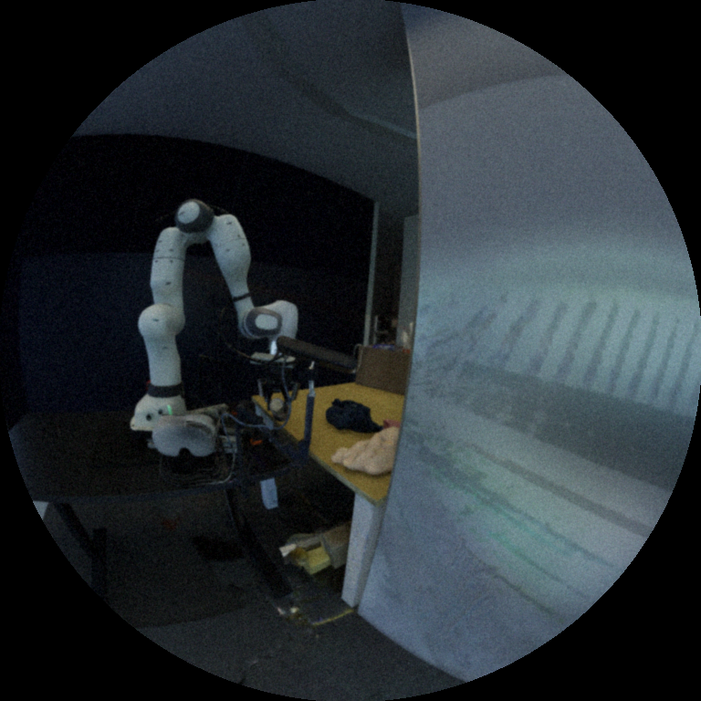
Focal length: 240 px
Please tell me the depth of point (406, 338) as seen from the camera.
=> About 161.3 cm.
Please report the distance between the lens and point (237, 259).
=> About 61.8 cm.
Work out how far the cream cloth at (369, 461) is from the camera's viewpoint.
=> About 64.5 cm.
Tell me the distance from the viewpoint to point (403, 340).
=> About 163.4 cm.
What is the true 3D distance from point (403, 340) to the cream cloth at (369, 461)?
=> About 110.8 cm.
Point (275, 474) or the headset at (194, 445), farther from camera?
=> Point (275, 474).
